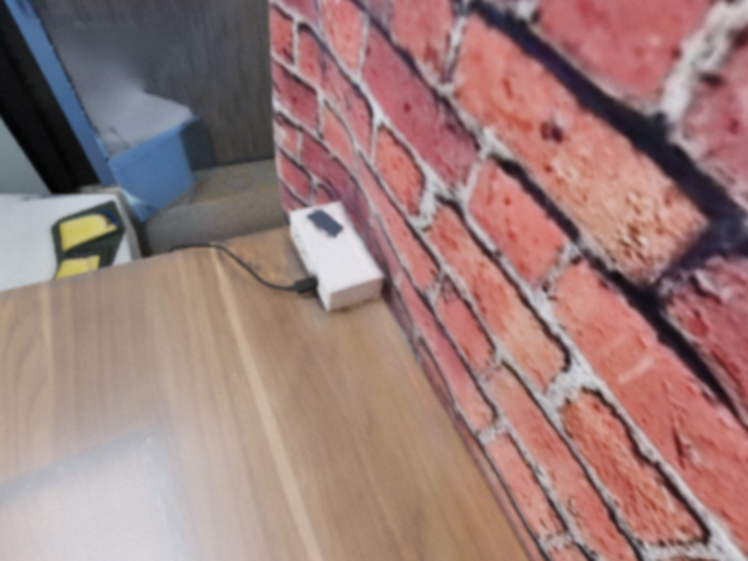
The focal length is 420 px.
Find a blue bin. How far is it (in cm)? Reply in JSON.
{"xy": [173, 173], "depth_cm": 157.4}
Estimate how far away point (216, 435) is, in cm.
40.7
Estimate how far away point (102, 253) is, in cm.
122.3
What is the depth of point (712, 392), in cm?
19.7
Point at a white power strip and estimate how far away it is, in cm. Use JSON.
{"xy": [342, 269], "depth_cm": 50.3}
